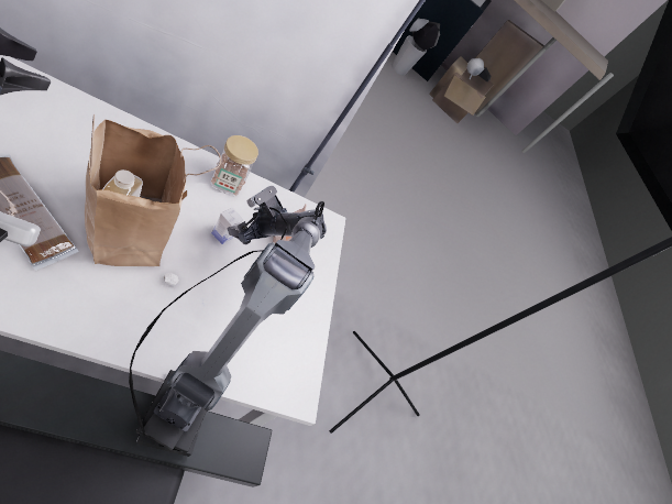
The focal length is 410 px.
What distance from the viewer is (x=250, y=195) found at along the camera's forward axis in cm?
127.7

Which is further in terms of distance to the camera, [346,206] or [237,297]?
[346,206]

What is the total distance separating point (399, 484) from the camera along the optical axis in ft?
6.015

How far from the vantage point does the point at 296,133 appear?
1520 millimetres

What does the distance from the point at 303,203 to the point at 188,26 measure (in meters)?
0.649

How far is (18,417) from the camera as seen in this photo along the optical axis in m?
0.756

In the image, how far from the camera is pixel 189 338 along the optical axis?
0.957 metres

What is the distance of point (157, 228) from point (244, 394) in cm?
42.7

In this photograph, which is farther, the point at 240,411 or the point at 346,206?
the point at 346,206

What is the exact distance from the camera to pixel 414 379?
217.9cm

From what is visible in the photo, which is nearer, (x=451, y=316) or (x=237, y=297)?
(x=237, y=297)

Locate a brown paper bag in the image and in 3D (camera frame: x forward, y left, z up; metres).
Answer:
(117,222), at (0.822, 0.444, 0.059)

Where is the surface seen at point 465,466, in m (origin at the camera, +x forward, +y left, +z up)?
(2.056, -0.650, -1.072)

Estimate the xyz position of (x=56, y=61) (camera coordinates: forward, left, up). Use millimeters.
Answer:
(1379, 954, 651)

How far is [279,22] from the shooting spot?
122.5 centimetres

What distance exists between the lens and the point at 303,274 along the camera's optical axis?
0.686 meters

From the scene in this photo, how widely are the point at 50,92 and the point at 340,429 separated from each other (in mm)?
1638

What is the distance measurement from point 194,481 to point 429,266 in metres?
1.846

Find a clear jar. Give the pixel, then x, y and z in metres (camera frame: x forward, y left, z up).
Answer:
(235, 156), at (1.114, 0.275, 0.261)
